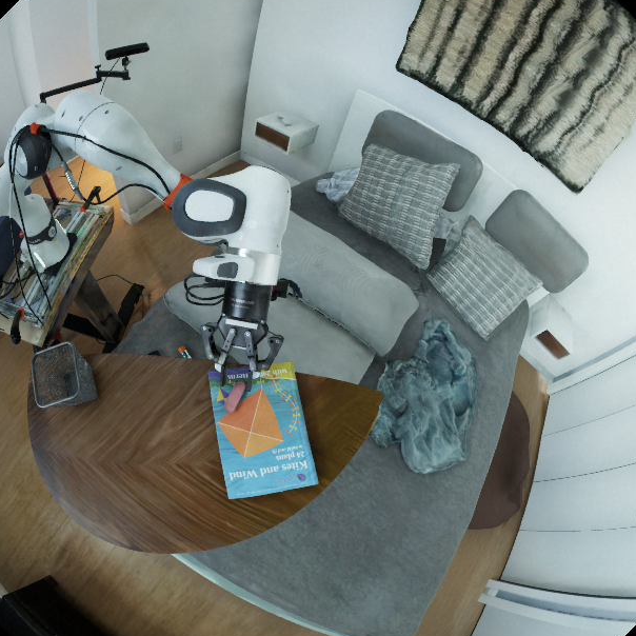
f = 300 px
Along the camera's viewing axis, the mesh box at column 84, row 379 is 0.41m out.
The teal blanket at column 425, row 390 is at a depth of 1.11m.
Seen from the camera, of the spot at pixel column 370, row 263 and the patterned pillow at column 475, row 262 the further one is the patterned pillow at column 475, row 262.
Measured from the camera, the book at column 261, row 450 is 0.48m away.
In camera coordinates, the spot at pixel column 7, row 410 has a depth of 1.03m.
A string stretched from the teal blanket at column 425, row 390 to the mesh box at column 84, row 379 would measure 1.09m.
